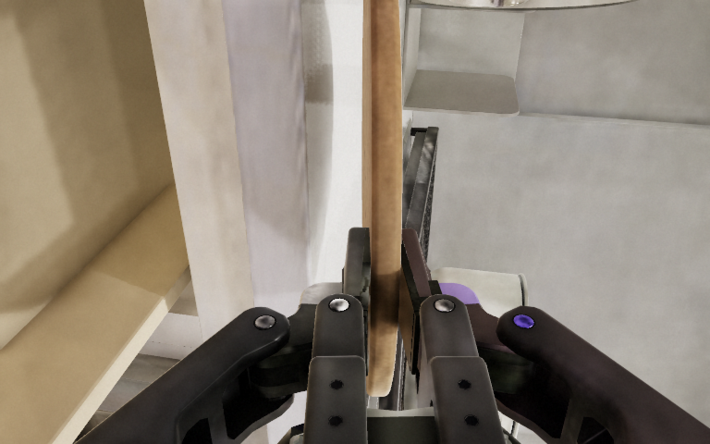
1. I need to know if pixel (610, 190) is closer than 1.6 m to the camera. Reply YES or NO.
YES
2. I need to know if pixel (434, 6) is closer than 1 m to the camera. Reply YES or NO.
YES
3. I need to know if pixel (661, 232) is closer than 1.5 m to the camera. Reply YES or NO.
YES
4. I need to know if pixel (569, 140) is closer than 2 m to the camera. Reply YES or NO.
YES
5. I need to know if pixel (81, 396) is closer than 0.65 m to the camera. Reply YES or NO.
YES
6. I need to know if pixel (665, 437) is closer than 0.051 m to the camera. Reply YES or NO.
NO
